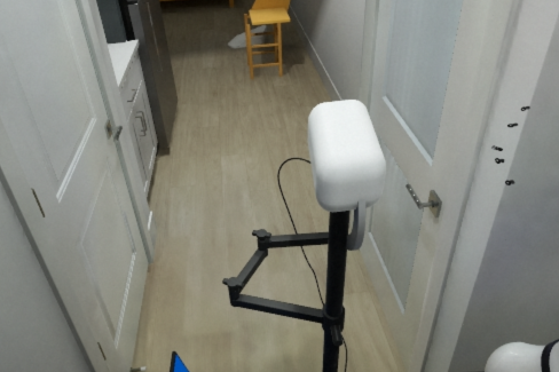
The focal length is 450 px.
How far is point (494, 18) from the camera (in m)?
1.023
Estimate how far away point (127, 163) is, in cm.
219.1
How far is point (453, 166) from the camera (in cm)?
132.5
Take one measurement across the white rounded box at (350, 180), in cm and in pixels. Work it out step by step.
Actual span ≈ 22.8 cm
Opposite edges: (338, 100), (360, 246)
Span in the image = √((360 − 338)² + (246 − 100)²) = 148 px
